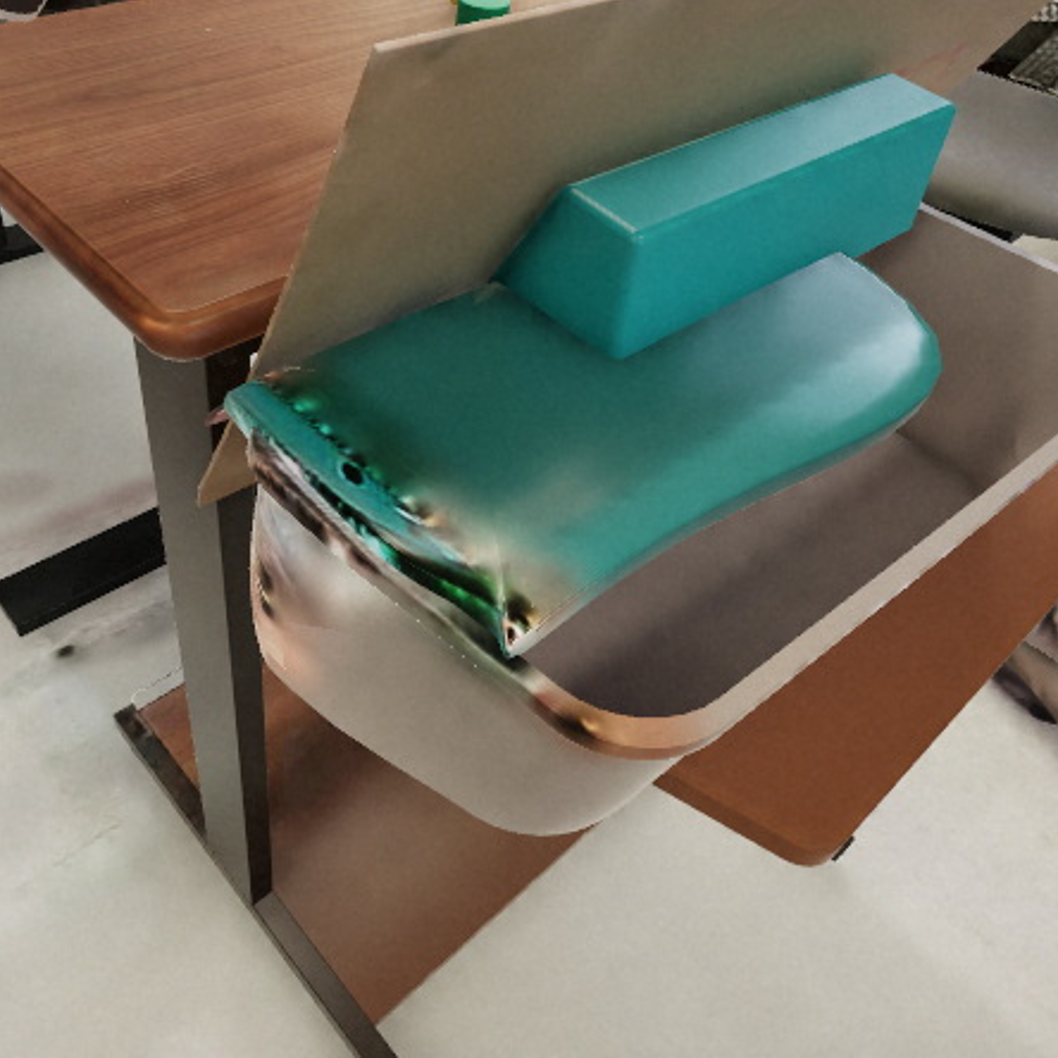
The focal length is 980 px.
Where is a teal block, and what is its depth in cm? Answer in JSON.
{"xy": [620, 268], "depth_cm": 40.0}
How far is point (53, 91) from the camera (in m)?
0.556
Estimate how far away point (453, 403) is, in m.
0.394
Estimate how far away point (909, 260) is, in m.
0.591
